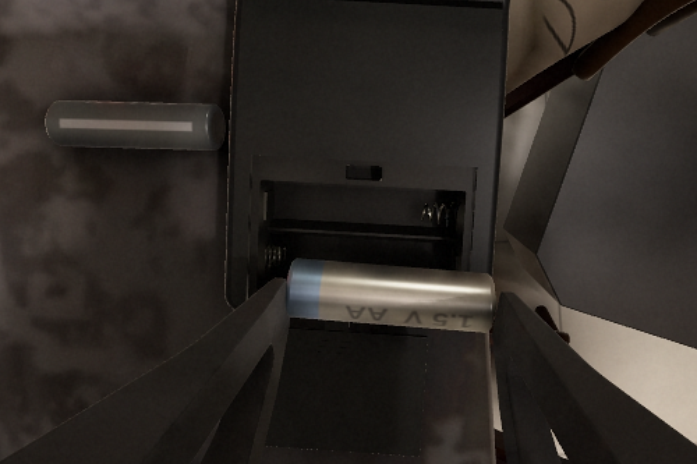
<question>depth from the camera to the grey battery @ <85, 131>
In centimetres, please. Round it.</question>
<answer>about 14 centimeters</answer>
